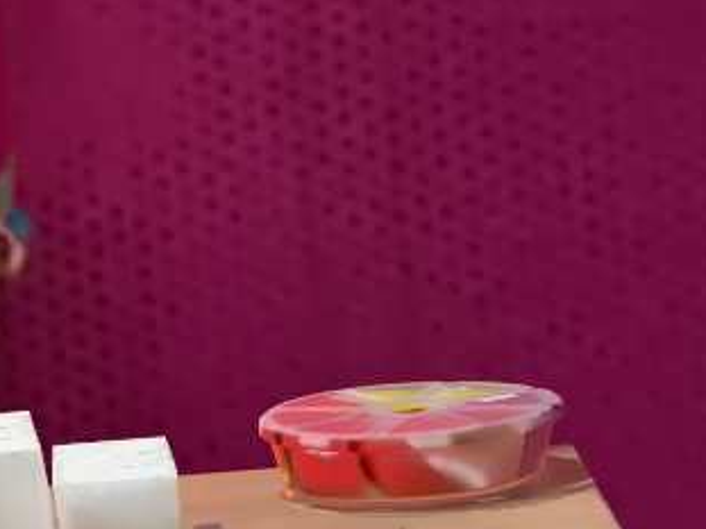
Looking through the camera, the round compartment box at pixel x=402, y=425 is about 2.4 m away.
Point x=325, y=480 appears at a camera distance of 2.3 m.
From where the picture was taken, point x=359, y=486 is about 2.3 m away.
